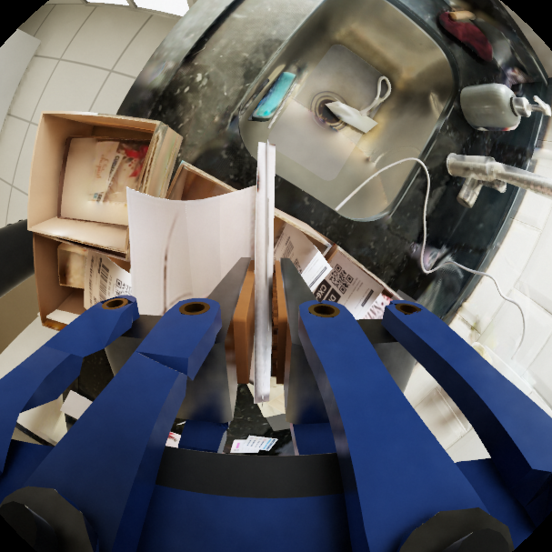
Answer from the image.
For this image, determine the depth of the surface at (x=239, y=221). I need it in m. Its depth is about 0.118m.
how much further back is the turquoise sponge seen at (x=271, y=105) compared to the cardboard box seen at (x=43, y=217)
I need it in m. Close to 0.132m.
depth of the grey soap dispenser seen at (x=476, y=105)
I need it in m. Estimated at 0.251m.
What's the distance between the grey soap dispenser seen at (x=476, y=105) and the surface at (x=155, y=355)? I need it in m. roughly 0.516m
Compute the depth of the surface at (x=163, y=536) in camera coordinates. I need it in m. It's roughly 0.011m from the lens.
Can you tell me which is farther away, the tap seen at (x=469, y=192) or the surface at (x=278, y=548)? The tap seen at (x=469, y=192) lies farther out.
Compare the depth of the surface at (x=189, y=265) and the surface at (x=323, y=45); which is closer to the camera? The surface at (x=189, y=265).
